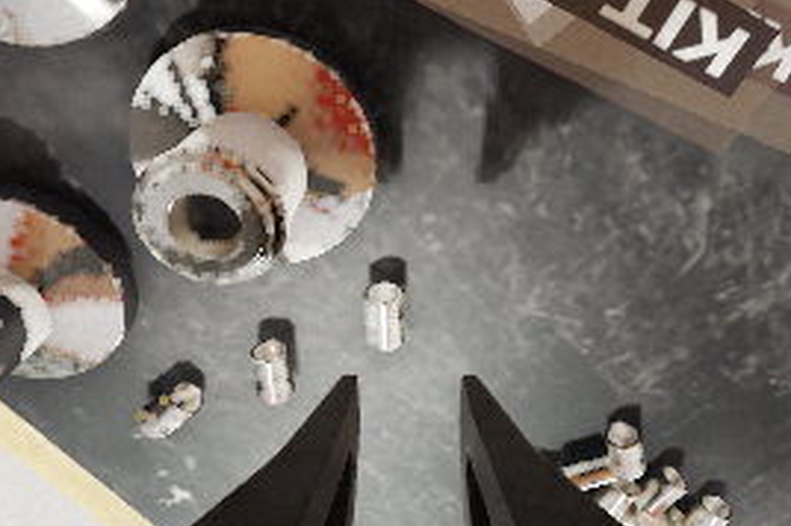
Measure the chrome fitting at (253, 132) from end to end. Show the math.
Real span ≈ 5.3 cm
Opposite edges: (253, 27), (253, 277)
Span in the image = 277 - 27 = 250 px
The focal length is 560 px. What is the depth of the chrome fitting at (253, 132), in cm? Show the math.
Distance = focal length × real span / span in the image = 560 × 5.3 / 250 = 11.9 cm
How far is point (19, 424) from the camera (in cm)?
18.0
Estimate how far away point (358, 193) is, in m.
0.132
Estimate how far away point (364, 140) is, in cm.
12.7
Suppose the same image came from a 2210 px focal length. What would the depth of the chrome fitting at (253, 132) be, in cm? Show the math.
Distance = focal length × real span / span in the image = 2210 × 5.3 / 250 = 46.9 cm
